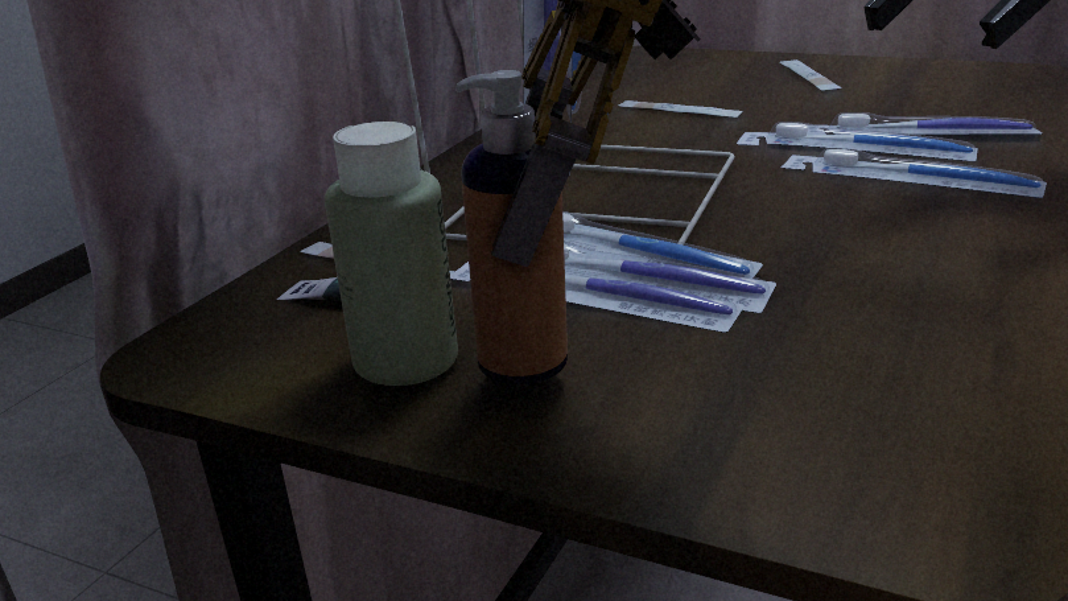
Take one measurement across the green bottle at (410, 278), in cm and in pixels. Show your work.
True size: about 6.9 cm
Endpoints: (339, 286), (450, 274)
Size in pixels = sqrt((450 - 339)^2 + (286 - 274)^2) = 112 px
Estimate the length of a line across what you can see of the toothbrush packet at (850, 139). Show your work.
True size: about 21.8 cm
Endpoints: (750, 132), (976, 148)
Size in pixels = sqrt((976 - 750)^2 + (148 - 132)^2) = 227 px
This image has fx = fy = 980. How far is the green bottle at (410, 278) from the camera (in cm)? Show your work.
Distance from the camera = focal length * true size / size in pixels = 980 * 6.9 / 112 = 60.4 cm
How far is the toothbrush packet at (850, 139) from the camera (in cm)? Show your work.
Distance from the camera = focal length * true size / size in pixels = 980 * 21.8 / 227 = 94.1 cm
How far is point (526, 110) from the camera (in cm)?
53.0
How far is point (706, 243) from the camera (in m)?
0.793
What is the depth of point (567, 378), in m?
0.625
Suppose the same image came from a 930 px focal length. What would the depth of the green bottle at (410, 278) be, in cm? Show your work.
Distance from the camera = focal length * true size / size in pixels = 930 * 6.9 / 112 = 57.3 cm
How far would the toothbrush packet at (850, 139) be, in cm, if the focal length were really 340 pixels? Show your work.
Distance from the camera = focal length * true size / size in pixels = 340 * 21.8 / 227 = 32.7 cm
